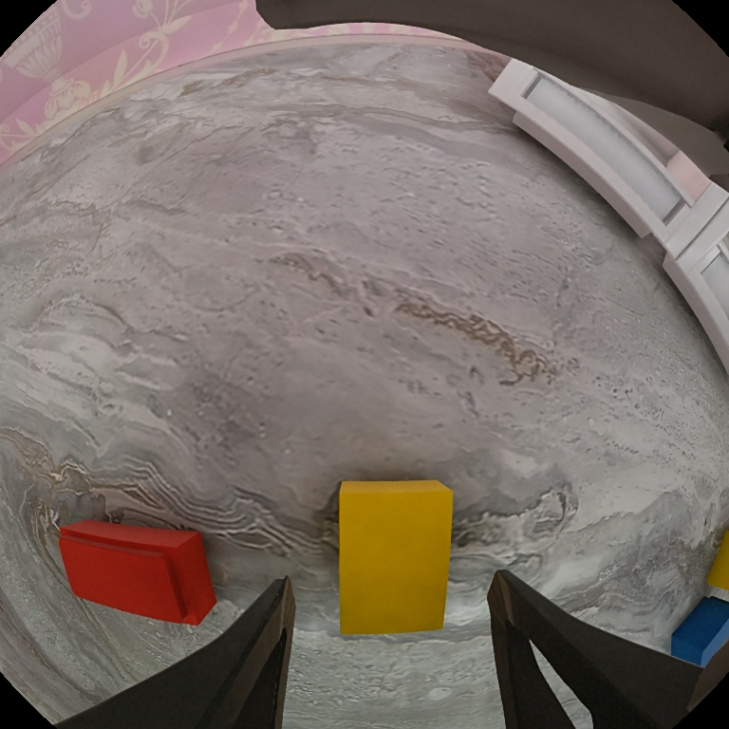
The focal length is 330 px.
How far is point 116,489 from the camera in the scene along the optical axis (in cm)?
10.4

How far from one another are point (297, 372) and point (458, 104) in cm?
17.7

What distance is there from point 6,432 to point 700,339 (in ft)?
1.360

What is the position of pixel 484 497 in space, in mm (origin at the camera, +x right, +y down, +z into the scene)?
(45, 49, 110)

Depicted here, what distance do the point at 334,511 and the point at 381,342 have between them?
0.206ft

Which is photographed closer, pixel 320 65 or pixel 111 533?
pixel 111 533

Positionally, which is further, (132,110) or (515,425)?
(132,110)

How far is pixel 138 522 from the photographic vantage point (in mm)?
103

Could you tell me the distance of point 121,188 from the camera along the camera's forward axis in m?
0.130

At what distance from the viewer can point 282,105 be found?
141 mm

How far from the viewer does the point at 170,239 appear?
0.124 meters

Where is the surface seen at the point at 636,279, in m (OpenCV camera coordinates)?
(0.145, -0.045, 0.129)

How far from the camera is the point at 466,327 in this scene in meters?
0.121

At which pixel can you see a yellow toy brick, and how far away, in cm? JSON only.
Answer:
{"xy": [397, 597], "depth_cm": 8.0}

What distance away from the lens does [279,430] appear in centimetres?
11.2

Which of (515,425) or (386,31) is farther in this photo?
(386,31)

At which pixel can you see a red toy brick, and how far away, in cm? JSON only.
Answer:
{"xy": [167, 570], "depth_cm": 7.8}

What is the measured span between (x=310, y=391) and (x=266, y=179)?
0.327ft

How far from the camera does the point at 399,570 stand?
0.267 ft
